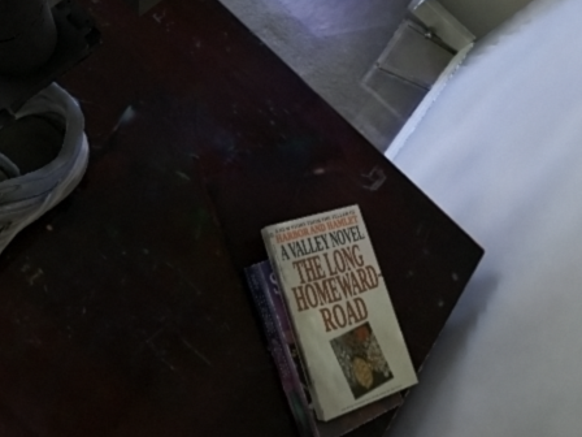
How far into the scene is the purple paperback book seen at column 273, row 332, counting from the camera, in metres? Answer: 0.608
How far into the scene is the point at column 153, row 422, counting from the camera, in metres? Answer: 0.559
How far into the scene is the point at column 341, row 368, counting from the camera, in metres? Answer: 0.595
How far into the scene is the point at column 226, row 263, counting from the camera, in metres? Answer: 0.620
